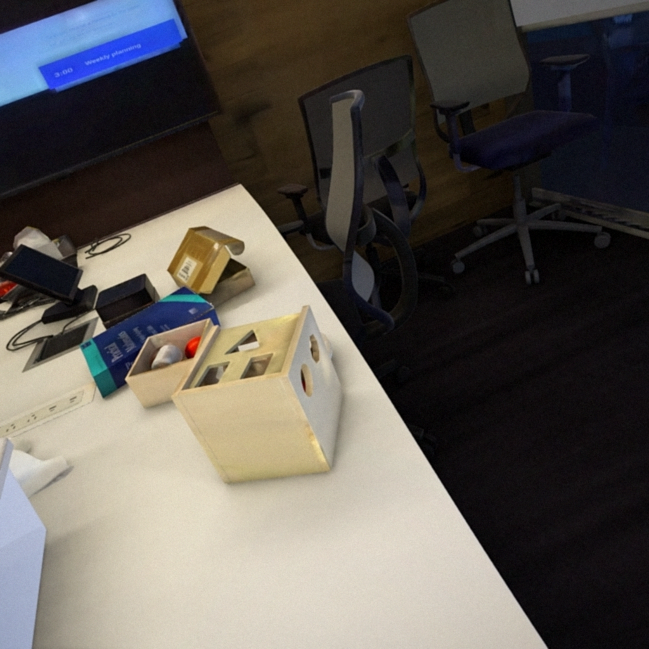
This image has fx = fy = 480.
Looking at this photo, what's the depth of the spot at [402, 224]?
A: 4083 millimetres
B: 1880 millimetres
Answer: B
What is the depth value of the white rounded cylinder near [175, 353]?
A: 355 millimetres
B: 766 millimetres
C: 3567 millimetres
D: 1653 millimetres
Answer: B
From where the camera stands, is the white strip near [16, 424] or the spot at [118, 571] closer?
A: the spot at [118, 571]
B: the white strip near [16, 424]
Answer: A
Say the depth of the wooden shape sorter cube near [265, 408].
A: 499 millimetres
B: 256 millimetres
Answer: A
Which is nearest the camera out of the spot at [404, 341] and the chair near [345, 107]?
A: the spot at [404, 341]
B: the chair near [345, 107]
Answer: B
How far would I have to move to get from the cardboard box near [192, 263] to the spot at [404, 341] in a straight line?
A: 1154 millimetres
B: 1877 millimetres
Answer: A
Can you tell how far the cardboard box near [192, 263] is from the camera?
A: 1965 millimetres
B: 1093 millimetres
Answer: B
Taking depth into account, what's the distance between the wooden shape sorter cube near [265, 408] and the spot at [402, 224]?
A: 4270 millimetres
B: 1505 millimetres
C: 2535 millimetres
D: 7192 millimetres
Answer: B
